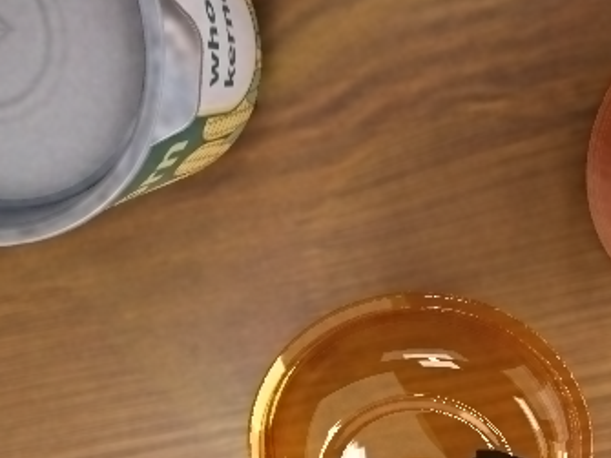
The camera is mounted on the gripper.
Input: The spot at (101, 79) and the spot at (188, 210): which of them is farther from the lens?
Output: The spot at (188, 210)
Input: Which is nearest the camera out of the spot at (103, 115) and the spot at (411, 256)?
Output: The spot at (103, 115)
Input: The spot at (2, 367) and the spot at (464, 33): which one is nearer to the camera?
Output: The spot at (464, 33)
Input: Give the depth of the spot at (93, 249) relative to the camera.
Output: 0.172 m
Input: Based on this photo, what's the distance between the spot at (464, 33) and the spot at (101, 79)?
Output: 0.079 m
